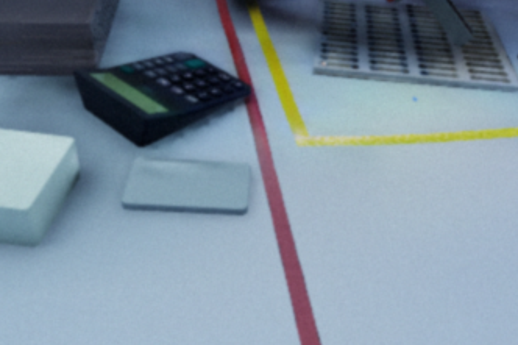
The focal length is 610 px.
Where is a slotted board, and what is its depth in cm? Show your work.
Position in the image: (353, 24)
Endpoints: (315, 34), (506, 52)
Apparent size = √((506 − 315)² + (52 − 34)²) = 192 px
Real size ≈ 24.2 cm
Depth = focal length × real size ÷ apparent size = 610 × 24.2 ÷ 192 = 76.9 cm
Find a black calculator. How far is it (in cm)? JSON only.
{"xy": [139, 114], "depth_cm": 54.4}
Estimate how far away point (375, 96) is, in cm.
67.2
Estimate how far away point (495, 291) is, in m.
0.46
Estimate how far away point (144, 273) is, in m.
0.45
